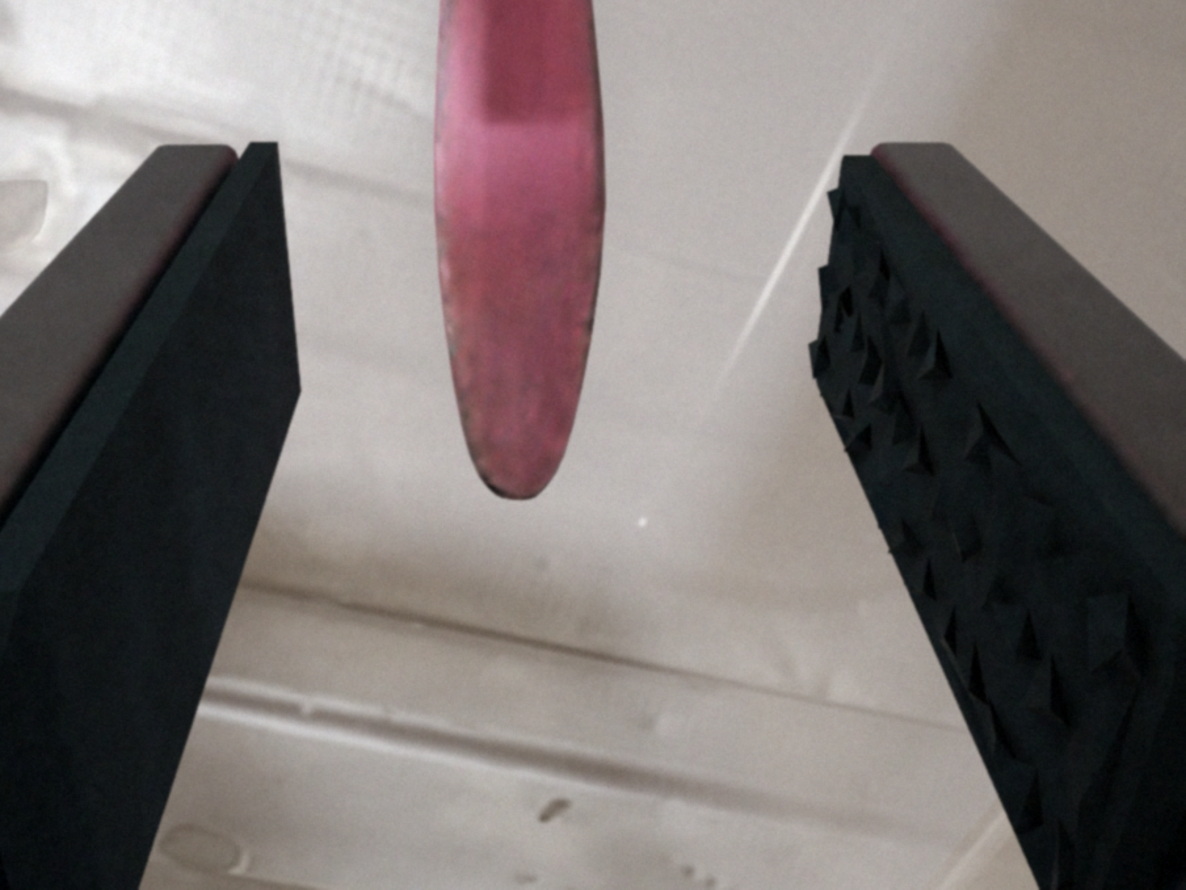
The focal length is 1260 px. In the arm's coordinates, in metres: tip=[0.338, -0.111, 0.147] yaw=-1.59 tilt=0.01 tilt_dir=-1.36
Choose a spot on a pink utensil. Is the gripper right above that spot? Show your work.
Pink utensil: pixel (530, 336)
Where the gripper would land: (538, 92)
Offset right in the picture ≈ 0.000 m
Offset up in the picture ≈ -0.030 m
Picture right, in the arm's axes = (cos(yaw), sin(yaw)) = (cos(-1.59), sin(-1.59)) = (-0.019, -1.000)
Picture up, in the arm's axes = (-sin(yaw), cos(yaw)) = (1.000, -0.019)
Move = offset right × picture right + offset up × picture up = 0.000 × (-0.019, -1.000) + (-0.030) × (1.000, -0.019) = (-0.030, 0.001) m
Goal = tip + move = (0.338, -0.111) + (-0.030, 0.001) = (0.308, -0.110) m
Distance to move = √((-0.030)² + 0.001²) = 0.030 m
Lined up (within 0.02 m)? 0.030 ≥ 0.02, so no
